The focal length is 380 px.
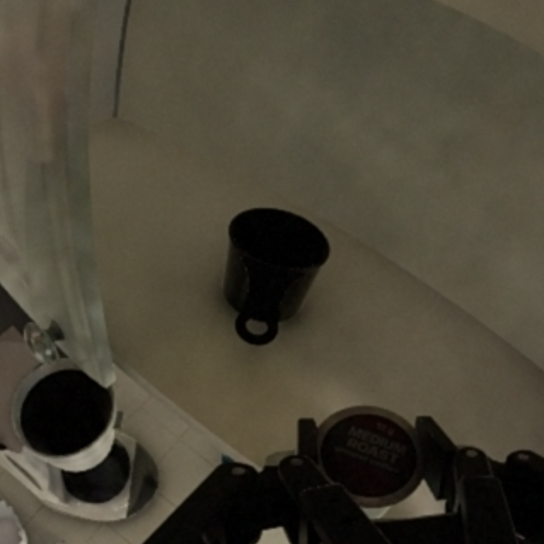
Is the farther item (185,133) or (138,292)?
(185,133)

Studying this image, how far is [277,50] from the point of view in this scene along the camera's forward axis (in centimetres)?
37.2

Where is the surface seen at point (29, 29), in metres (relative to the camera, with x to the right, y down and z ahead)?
(-0.088, -0.094, 0.104)

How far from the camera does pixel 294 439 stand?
0.755 feet

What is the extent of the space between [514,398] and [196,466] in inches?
22.76

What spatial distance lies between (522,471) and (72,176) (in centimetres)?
19.9

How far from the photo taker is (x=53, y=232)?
0.161 metres

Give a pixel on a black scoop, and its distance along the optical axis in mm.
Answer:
(260, 253), 339 mm

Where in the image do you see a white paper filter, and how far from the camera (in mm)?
[2, 527], 461 mm

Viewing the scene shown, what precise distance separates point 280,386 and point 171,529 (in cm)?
18.8

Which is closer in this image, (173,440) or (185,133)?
(185,133)

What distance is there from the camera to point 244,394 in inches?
9.75

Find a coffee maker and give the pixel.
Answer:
(72, 420)

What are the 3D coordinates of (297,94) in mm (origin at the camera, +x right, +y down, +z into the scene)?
(23, -193, 385)

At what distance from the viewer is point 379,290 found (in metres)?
0.366

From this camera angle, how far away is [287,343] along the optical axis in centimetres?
29.0

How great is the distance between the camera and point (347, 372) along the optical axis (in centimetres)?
28.1

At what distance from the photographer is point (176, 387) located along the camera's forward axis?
0.788ft

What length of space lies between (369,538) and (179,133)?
20.64 inches

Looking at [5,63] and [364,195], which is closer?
[5,63]
